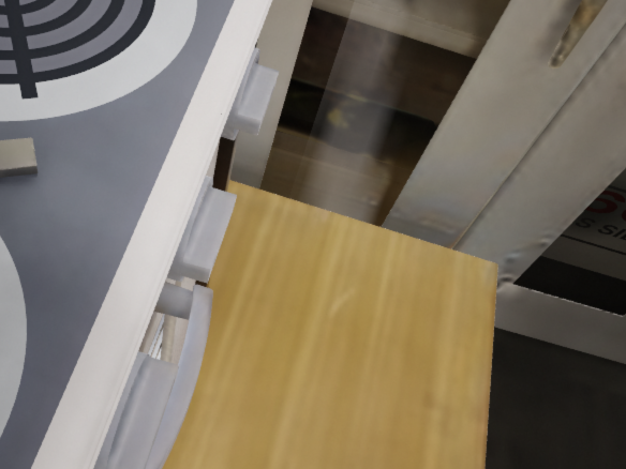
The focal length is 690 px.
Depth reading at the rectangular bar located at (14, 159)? about 17.5 centimetres
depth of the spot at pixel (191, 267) about 23.3 centimetres
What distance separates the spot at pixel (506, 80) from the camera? about 78.2 centimetres
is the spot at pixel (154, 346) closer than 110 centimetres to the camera yep
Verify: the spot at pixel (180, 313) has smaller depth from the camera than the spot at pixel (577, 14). yep
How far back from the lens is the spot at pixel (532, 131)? about 83.5 centimetres
